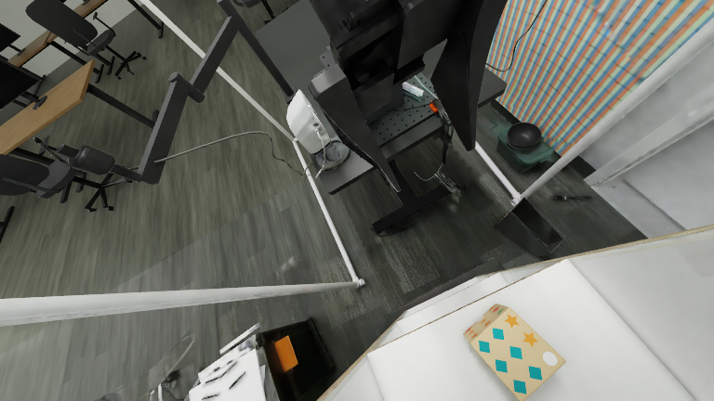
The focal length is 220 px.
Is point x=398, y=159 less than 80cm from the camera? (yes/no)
No.
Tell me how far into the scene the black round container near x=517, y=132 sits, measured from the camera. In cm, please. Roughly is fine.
Around 128cm.
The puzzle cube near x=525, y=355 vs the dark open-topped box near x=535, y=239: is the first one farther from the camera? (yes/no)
No.
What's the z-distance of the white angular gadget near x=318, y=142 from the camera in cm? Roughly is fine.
Around 60cm.
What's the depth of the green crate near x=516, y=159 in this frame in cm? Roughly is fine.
Around 129cm.
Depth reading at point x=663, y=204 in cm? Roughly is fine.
Around 106cm.
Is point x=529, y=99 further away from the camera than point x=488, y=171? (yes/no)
No.
